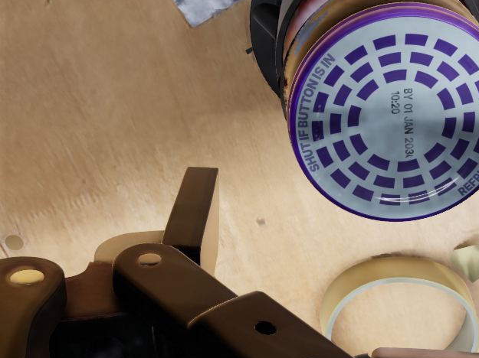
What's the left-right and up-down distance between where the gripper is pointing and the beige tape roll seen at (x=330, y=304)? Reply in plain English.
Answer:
The end effector points straight at the beige tape roll seen at (x=330, y=304) after shifting 4 millimeters to the left and 140 millimeters down.
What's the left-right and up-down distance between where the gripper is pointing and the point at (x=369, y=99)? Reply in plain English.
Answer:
The end effector points straight at the point at (x=369, y=99) after shifting 3 millimeters to the left and 11 millimeters up.
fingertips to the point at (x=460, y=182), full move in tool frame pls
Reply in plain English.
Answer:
The fingertips will meet the point at (x=460, y=182) after a gripper-frame move of 26 millimeters to the right, 14 millimeters down and 36 millimeters forward.
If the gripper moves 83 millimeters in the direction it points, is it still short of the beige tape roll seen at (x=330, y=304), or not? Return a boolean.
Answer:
true
